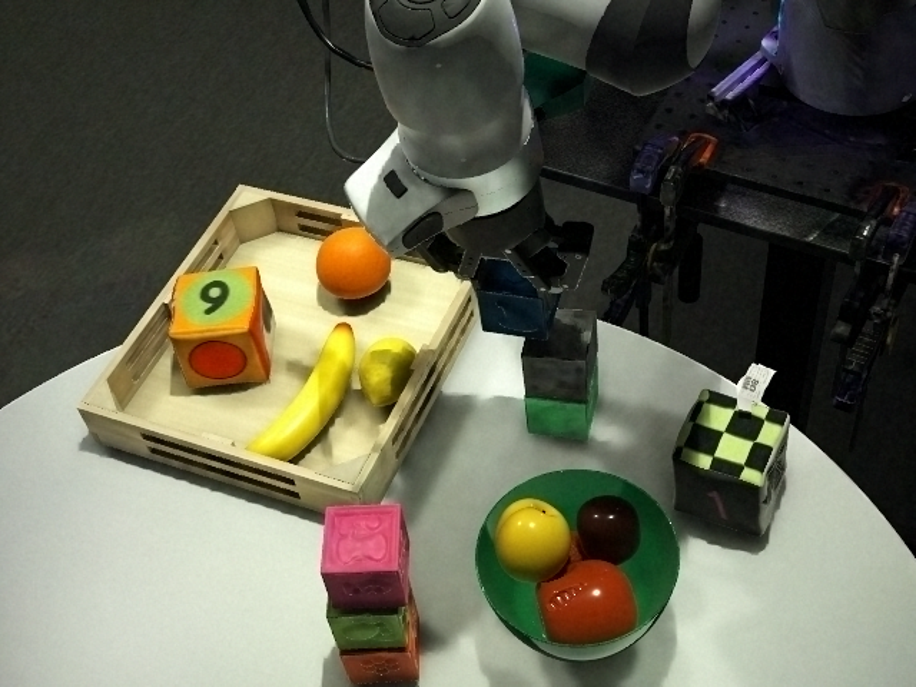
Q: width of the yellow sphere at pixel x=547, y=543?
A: Around 58 mm, I'd say.
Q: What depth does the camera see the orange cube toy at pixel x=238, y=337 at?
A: I'd say 1162 mm.
